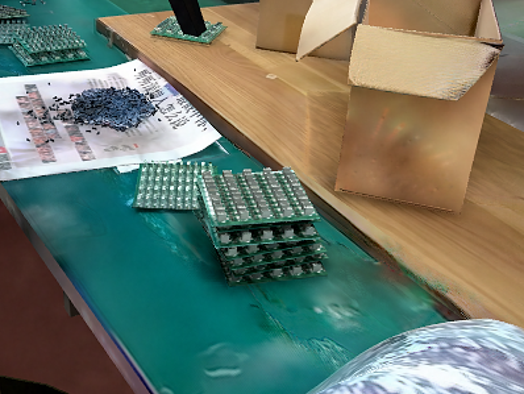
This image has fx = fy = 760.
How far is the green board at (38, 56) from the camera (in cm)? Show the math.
True span ≈ 8.9 cm
Endpoints: (15, 54), (81, 60)
Span in pixels = √((81 - 15)² + (60 - 54)²) = 66 px
Depth = focal length × true span / span in pixels = 760 × 8.9 / 66 = 102.5 cm
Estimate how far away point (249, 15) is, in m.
1.212
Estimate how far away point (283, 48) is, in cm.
106.9
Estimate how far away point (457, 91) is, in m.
0.614
